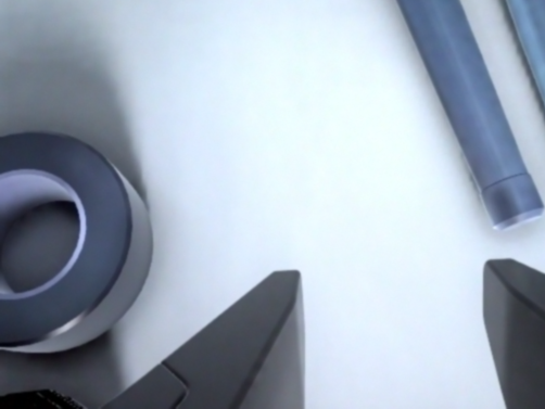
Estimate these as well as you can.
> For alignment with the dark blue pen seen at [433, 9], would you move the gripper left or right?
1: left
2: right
2
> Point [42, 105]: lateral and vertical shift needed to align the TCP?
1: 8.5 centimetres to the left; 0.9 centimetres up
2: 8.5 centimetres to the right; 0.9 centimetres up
1
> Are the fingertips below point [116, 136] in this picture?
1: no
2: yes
2
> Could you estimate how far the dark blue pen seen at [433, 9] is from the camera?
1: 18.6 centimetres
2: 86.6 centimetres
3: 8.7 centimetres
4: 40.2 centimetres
1
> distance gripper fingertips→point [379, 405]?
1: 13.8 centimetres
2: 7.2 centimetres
2
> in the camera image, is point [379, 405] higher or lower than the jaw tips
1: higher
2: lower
2
